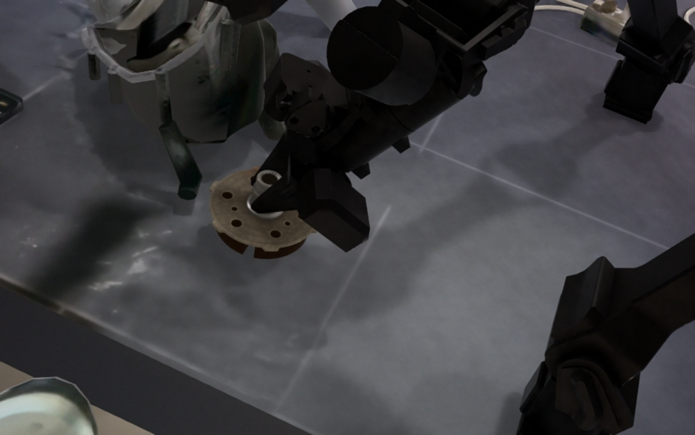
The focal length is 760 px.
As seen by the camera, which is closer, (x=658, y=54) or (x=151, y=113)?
(x=151, y=113)

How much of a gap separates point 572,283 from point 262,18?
1.022ft

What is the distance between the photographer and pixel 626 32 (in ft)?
3.054

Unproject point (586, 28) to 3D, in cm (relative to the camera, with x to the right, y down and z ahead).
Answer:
(37.1, -29.3, 118.0)

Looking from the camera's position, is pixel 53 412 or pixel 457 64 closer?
pixel 53 412

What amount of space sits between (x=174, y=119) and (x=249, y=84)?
79 millimetres

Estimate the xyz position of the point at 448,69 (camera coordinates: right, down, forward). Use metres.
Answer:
(0.076, -0.112, 0.575)

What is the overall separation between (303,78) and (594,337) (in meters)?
0.282

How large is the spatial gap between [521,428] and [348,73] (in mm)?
316

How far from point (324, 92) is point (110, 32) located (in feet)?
1.017

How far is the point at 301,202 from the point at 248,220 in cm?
11.2

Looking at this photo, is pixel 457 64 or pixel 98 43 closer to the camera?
pixel 457 64

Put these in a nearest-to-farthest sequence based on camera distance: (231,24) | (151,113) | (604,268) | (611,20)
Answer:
(604,268)
(231,24)
(151,113)
(611,20)

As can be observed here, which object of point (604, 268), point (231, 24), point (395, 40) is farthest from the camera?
point (231, 24)

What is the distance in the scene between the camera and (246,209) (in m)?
0.669

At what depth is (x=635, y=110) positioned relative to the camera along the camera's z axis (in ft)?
3.314

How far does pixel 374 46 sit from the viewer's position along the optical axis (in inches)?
19.71

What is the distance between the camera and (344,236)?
576mm

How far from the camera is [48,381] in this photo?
0.516 metres

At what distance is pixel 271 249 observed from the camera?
25.28 inches

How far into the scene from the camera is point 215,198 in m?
0.671

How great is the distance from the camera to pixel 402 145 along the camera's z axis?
60.8 centimetres

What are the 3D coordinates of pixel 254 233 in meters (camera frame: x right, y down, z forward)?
(-0.079, 0.014, 0.651)
